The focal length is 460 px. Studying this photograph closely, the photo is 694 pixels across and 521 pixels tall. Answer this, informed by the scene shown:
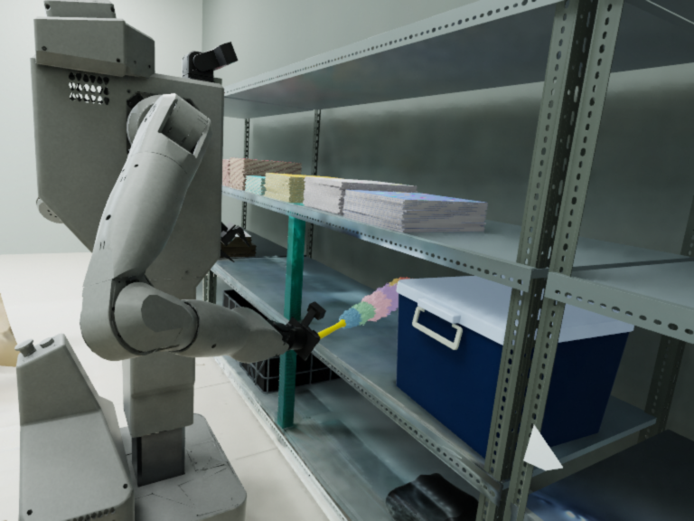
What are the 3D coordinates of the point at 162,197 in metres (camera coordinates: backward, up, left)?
(-0.776, 0.106, 0.311)

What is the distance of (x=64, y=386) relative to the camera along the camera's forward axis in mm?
1095

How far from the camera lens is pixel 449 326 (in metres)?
1.019

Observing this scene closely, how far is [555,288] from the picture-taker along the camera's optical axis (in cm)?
76.0

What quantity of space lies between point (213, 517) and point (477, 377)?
750 millimetres

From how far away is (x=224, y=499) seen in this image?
1203 mm

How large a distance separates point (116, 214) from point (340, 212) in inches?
29.36

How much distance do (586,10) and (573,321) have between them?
57.6 centimetres

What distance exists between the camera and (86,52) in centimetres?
90.5

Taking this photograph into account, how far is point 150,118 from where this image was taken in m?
0.878

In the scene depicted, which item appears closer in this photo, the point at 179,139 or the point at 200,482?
the point at 179,139

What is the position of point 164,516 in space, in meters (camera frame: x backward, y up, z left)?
(-1.132, -0.629, 0.449)

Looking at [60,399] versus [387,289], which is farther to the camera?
[387,289]

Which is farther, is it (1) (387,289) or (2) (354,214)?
(1) (387,289)

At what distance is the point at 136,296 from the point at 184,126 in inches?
14.97

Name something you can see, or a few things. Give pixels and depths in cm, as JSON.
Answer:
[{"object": "multicoloured feather duster", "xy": [370, 308], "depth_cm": 144.0}]

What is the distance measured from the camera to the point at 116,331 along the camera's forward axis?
2.169 ft

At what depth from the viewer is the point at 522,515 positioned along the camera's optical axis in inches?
32.98
